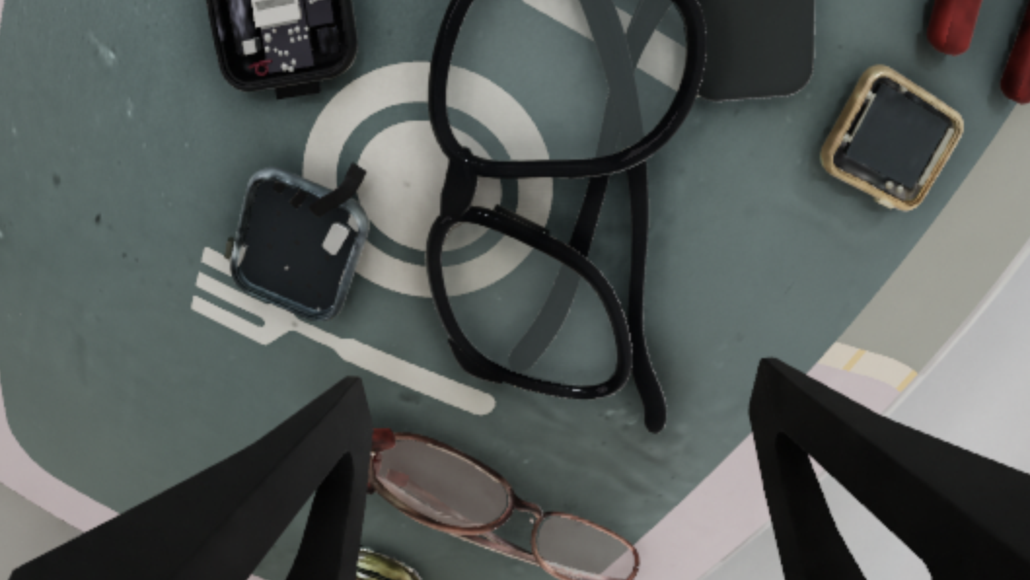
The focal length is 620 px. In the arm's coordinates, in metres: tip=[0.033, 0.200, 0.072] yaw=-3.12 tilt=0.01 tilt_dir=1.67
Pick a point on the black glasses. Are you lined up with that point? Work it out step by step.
Black glasses: at (567, 80)
Going straight down, the gripper lands at: (550, 221)
Offset right in the image ≈ 0.004 m
Offset up in the image ≈ 0.044 m
Image right, in the arm's axes = (cos(yaw), sin(yaw)) = (cos(-3.12), sin(-3.12)) = (-1.000, -0.022)
Image up, in the arm's axes = (-sin(yaw), cos(yaw)) = (0.022, -1.000)
Move = offset right × image right + offset up × image up = 0.004 × (-1.000, -0.022) + 0.044 × (0.022, -1.000) = (-0.003, -0.044) m
New position = tip + move = (0.033, 0.200) + (-0.003, -0.044) = (0.030, 0.156) m
Distance to move = √((-0.003)² + (-0.044)²) = 0.044 m
Lined up (within 0.02 m)? 0.044 ≥ 0.02, so no
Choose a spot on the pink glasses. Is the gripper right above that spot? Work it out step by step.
Pink glasses: at (464, 493)
Going straight down, the gripper lands at: (550, 221)
Offset right in the image ≈ -0.033 m
Offset up in the image ≈ -0.104 m
Image right, in the arm's axes = (cos(yaw), sin(yaw)) = (cos(-3.12), sin(-3.12)) = (-1.000, -0.022)
Image up, in the arm's axes = (-sin(yaw), cos(yaw)) = (0.022, -1.000)
Move = offset right × image right + offset up × image up = -0.033 × (-1.000, -0.022) + (-0.104) × (0.022, -1.000) = (0.031, 0.105) m
New position = tip + move = (0.033, 0.200) + (0.031, 0.105) = (0.064, 0.305) m
Distance to move = √(0.031² + 0.105²) = 0.109 m
Lined up (within 0.02 m)? 0.109 ≥ 0.02, so no
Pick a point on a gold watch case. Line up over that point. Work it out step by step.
Gold watch case: at (900, 158)
Going straight down, the gripper lands at: (550, 221)
Offset right in the image ≈ 0.104 m
Offset up in the image ≈ 0.024 m
Image right, in the arm's axes = (cos(yaw), sin(yaw)) = (cos(-3.12), sin(-3.12)) = (-1.000, -0.022)
Image up, in the arm's axes = (-sin(yaw), cos(yaw)) = (0.022, -1.000)
Move = offset right × image right + offset up × image up = 0.104 × (-1.000, -0.022) + 0.024 × (0.022, -1.000) = (-0.103, -0.026) m
New position = tip + move = (0.033, 0.200) + (-0.103, -0.026) = (-0.070, 0.174) m
Distance to move = √((-0.103)² + (-0.026)²) = 0.106 m
Already lined up (within 0.02 m)? 0.106 ≥ 0.02, so no
